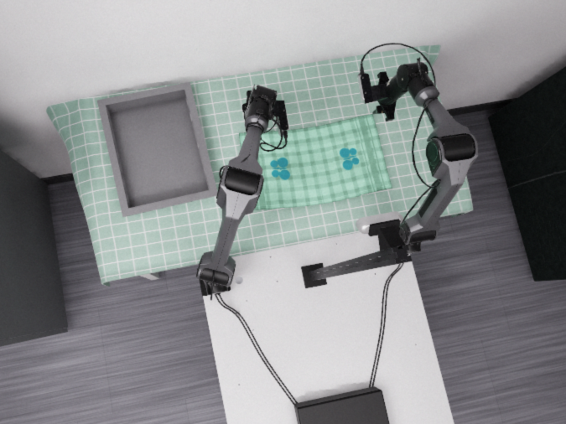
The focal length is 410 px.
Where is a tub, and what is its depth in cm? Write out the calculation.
Pixel: (167, 163)
Endpoints: (144, 90), (170, 206)
Span in the image = sqrt((170 - 144)^2 + (206 - 90)^2) = 119 px
Real span: about 38.2 cm
Distance = focal length * real span / span in the image = 410 * 38.2 / 119 = 131.6 cm
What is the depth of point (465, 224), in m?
2.15
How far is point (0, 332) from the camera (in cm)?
128.4
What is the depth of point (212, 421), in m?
1.92
